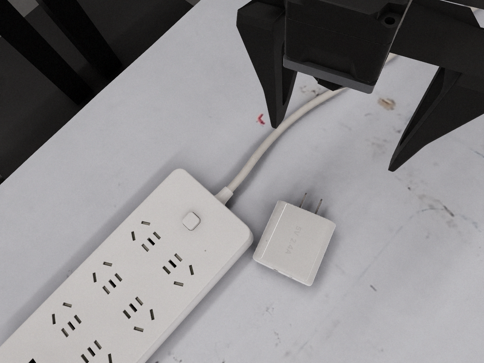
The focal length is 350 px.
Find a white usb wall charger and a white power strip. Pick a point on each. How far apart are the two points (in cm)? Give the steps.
White usb wall charger: at (295, 231), depth ~ 25.9 cm
White power strip: at (149, 270), depth ~ 26.7 cm
Offset across the image ~ 11.5 cm
Depth offset = 26.7 - 25.9 = 0.8 cm
Total distance = sqrt(offset across the image**2 + depth offset**2) = sqrt(11.5**2 + 0.8**2) = 11.5 cm
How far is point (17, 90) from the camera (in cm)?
85.3
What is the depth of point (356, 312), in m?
0.263
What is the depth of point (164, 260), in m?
0.268
